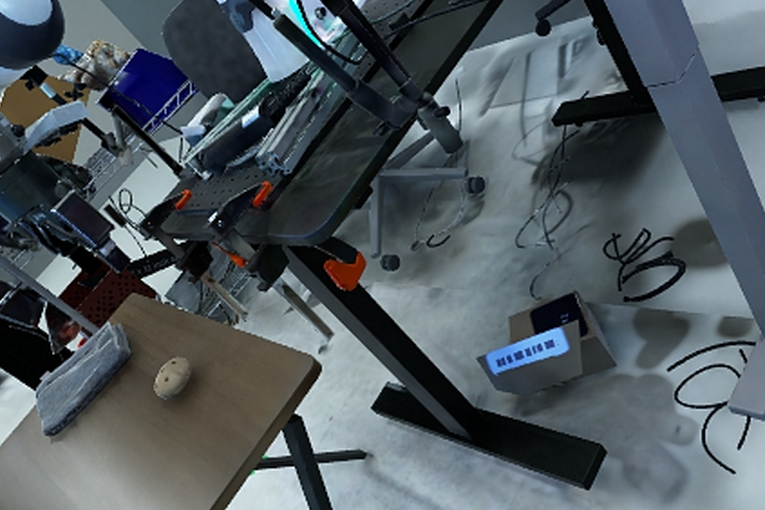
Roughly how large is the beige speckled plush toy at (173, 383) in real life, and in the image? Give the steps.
Real span ≈ 5.0 cm
Edge pixels: (173, 358), (173, 399)
Span in pixels = 399 - 358 = 41 px
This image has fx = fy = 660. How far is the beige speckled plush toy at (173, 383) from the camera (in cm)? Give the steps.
Depth = focal length * real span / span in pixels = 660 * 5.0 / 41 = 80.5 cm
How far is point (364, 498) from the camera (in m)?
1.508
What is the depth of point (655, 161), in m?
1.645
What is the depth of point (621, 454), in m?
1.191
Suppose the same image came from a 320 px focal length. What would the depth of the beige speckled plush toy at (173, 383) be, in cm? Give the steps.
Depth = focal length * real span / span in pixels = 320 * 5.0 / 41 = 39.0 cm
